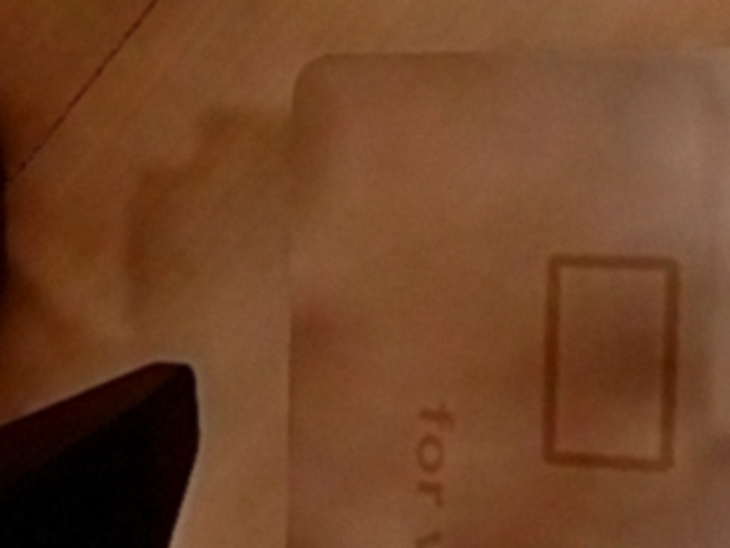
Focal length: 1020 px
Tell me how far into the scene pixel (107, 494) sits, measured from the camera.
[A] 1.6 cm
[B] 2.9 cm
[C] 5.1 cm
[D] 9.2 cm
[D] 9.2 cm
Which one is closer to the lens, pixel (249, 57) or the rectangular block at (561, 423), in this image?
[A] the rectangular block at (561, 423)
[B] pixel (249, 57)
[A] the rectangular block at (561, 423)
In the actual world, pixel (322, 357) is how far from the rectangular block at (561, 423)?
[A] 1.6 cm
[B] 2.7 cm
[B] 2.7 cm
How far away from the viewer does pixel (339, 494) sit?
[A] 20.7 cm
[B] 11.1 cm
[B] 11.1 cm
